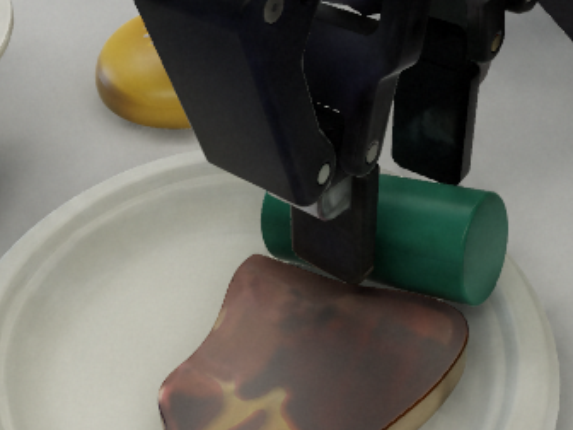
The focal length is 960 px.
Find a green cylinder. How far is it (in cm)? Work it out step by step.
Pixel: (439, 251)
Opposite edges: (428, 296), (447, 184)
Size in the image = sqrt((447 - 428)^2 + (296 - 184)^2) = 114 px
Physical size ≈ 2.9 cm
Distance = focal length * physical size / size in the image = 960 * 2.9 / 114 = 24.4 cm
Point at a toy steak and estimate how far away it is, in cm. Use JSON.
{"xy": [369, 372], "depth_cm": 23.0}
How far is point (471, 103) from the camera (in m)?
0.249
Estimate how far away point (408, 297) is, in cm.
24.9
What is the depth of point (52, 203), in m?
0.316
